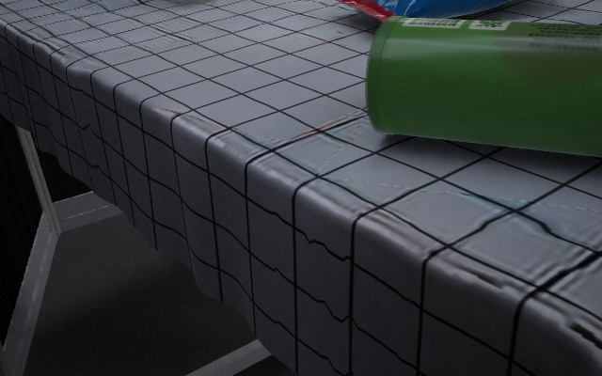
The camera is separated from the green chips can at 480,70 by 36cm.
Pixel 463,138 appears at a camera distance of 39cm.
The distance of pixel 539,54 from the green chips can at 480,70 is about 3cm.
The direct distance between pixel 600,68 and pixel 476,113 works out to 6cm.
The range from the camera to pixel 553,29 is 36cm.
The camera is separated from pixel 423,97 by 38cm.
